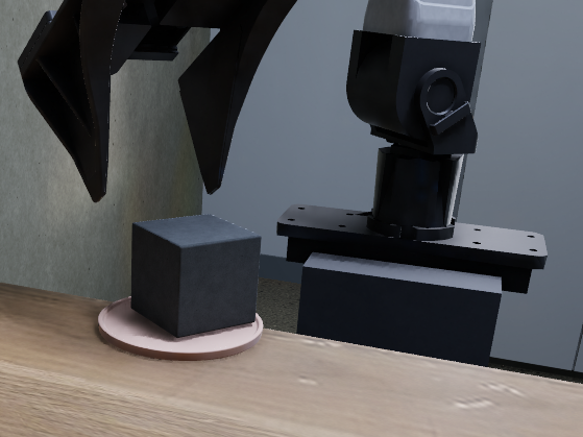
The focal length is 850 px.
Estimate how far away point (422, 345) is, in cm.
61.5
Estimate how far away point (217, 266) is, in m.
0.459
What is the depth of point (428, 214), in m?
0.620
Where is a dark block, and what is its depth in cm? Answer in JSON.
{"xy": [185, 256], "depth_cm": 44.4}
